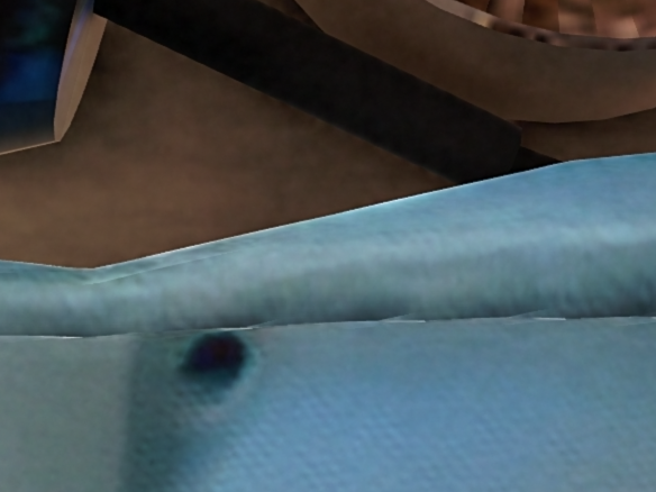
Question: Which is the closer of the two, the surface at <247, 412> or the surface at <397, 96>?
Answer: The surface at <247, 412>.

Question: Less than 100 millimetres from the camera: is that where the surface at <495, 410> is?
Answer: No.

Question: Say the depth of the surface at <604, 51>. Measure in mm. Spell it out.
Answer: Two hundred fifteen millimetres.

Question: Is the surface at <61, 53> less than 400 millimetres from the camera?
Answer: Yes.

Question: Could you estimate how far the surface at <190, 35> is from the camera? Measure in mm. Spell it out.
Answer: Two hundred seventeen millimetres.

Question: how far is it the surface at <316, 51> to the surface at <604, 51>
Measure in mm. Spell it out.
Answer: Forty-one millimetres.

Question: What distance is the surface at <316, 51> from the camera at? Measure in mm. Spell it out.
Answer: Two hundred nineteen millimetres.

